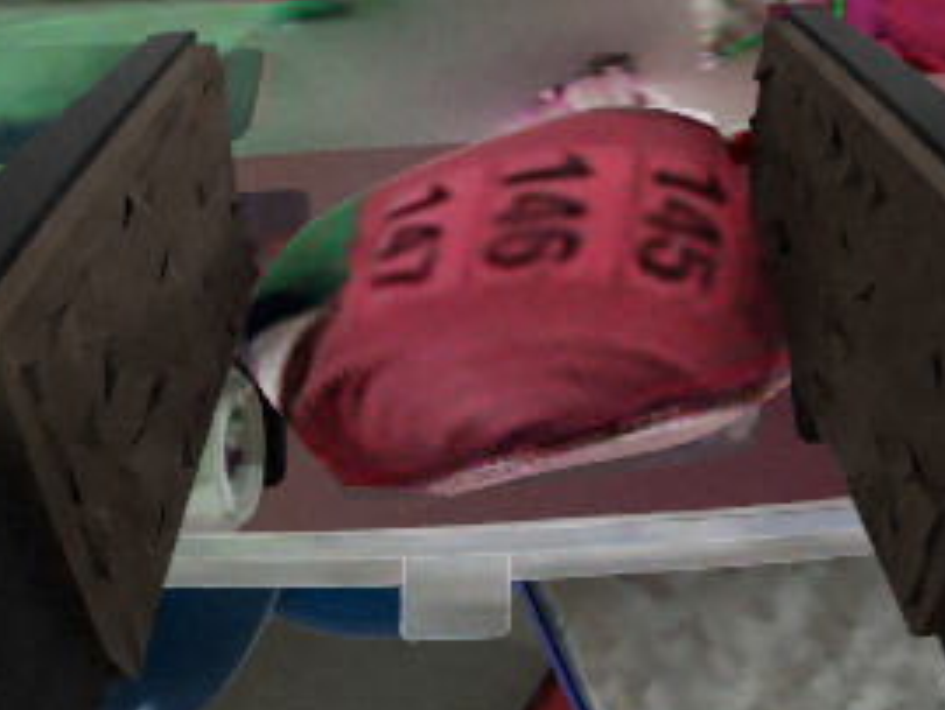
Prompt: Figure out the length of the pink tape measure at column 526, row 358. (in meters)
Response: I'd guess 0.04 meters.

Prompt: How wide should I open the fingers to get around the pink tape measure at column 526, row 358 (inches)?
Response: 1 inch

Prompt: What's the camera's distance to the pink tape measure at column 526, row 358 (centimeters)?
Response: The pink tape measure at column 526, row 358 sits about 7 centimeters away.

